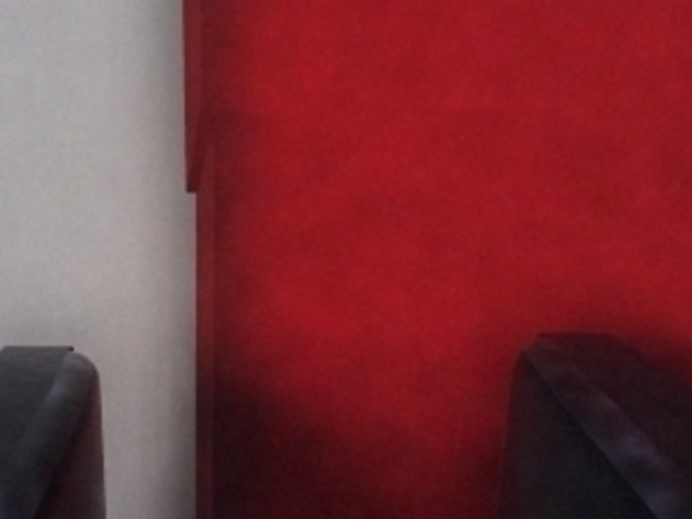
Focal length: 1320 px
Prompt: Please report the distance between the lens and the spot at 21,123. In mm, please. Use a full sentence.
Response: The image puts the spot at 21,123 at a depth of 94 mm.

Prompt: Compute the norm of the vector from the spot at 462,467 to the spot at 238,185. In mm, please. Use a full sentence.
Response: Between the spot at 462,467 and the spot at 238,185, the distance is 24 mm.

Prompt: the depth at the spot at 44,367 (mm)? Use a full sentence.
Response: The camera sees the spot at 44,367 at a depth of 72 mm.

